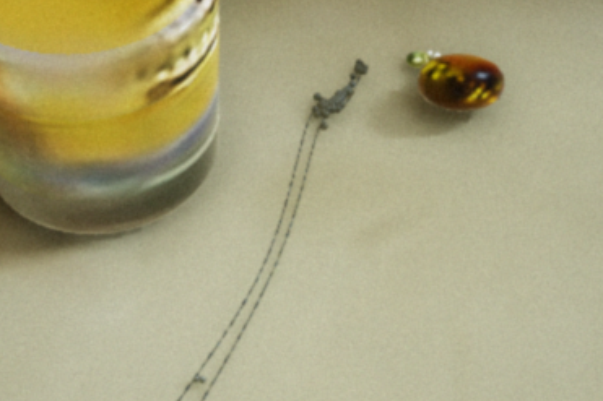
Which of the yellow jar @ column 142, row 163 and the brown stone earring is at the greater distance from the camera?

the brown stone earring

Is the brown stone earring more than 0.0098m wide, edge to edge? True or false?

true

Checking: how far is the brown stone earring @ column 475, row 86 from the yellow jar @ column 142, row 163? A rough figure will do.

0.10m

